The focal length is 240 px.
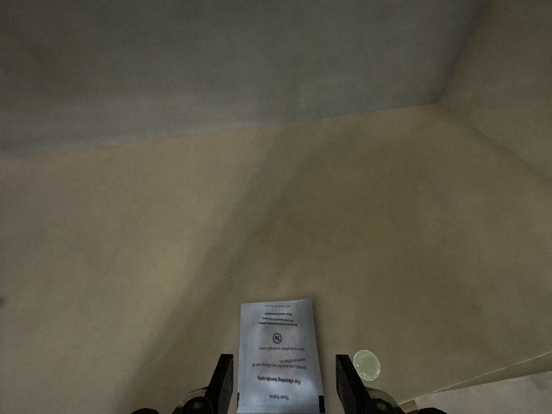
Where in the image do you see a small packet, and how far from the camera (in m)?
[266,383], 0.176 m

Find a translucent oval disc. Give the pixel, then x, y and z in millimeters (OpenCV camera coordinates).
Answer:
(362,361), at (66, 117, 181)

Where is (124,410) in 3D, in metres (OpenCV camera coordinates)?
(-0.108, 0.145, 0.170)

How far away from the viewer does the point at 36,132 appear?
0.349m

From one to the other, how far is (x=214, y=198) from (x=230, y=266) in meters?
0.102

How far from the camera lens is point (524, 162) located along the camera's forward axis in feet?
1.154

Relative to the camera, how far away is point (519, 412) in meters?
0.356

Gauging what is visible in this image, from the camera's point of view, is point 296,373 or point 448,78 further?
point 448,78

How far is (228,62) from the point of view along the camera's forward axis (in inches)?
13.45

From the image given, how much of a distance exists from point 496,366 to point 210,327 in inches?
9.04

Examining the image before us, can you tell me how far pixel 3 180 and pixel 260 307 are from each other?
40.6 cm

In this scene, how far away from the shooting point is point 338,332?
202 millimetres

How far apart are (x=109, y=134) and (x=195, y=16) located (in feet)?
0.715

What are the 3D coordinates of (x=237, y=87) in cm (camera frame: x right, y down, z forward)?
(-5.9, -18.5, 37.0)

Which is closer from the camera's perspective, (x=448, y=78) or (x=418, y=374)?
(x=418, y=374)

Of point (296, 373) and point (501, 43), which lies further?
point (501, 43)

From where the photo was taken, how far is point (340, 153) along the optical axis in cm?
36.9

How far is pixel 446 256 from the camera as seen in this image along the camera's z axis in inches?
9.82

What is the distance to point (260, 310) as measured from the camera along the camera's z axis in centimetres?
21.3
